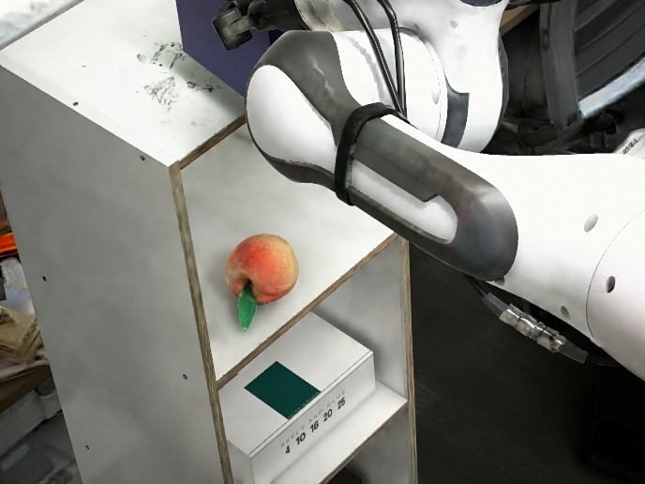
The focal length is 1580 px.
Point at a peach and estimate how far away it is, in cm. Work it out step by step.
Position in the image: (261, 279)
Opposite edges: (234, 294), (289, 244)
Span in pixels = √((289 - 234)² + (294 - 244)²) = 74 px
Real span ≈ 7.7 cm
Distance = focal length · real span / span in pixels = 1580 · 7.7 / 74 = 164.4 cm
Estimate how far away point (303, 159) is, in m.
1.023
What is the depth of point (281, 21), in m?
1.205
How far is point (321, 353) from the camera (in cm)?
191.8
